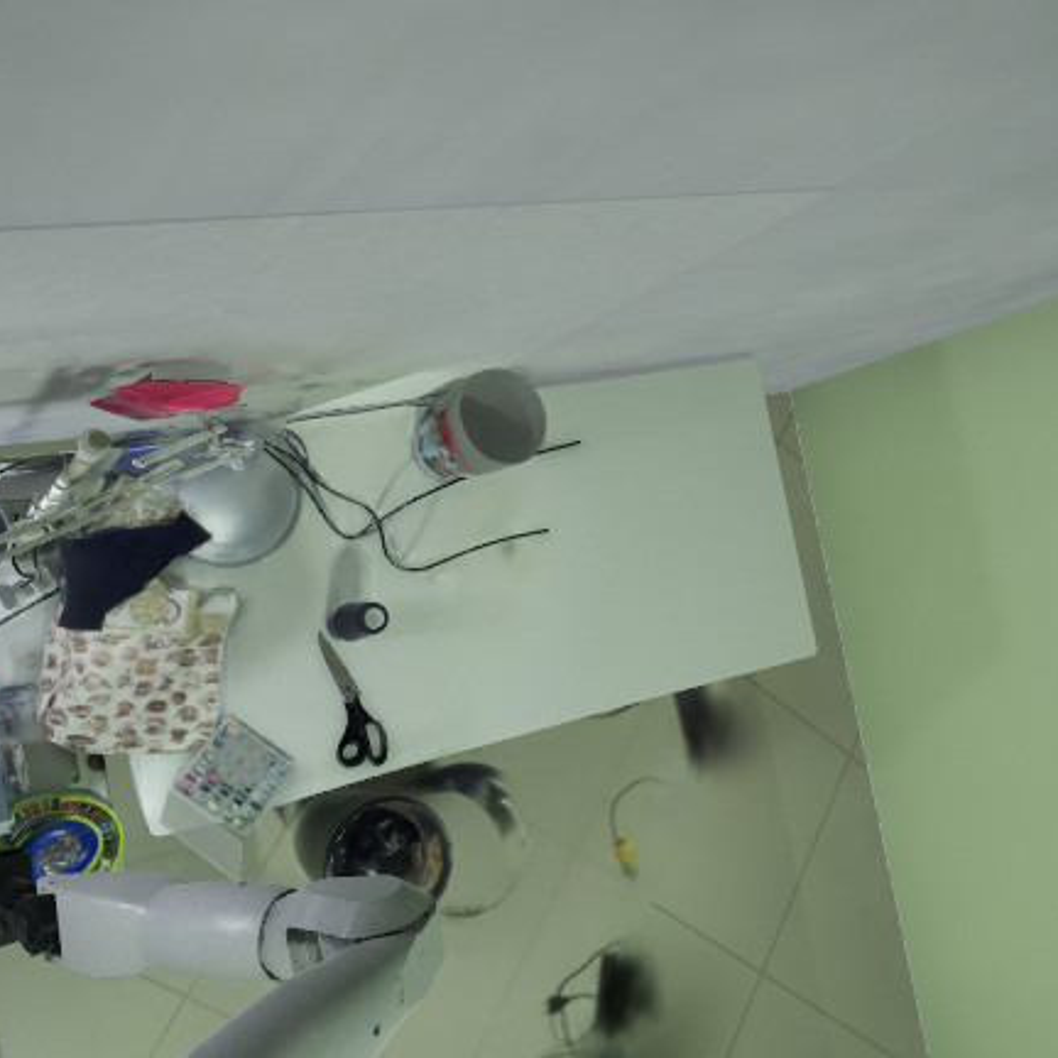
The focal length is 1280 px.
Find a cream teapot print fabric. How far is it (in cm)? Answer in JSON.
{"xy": [187, 686], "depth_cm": 171.3}
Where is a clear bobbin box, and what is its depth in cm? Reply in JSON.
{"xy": [243, 792], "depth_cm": 171.7}
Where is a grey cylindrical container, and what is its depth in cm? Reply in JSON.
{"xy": [515, 420], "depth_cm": 195.2}
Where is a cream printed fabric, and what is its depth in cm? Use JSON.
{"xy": [189, 613], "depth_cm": 170.6}
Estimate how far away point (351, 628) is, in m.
1.773
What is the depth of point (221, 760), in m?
1.720
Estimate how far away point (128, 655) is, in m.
1.665
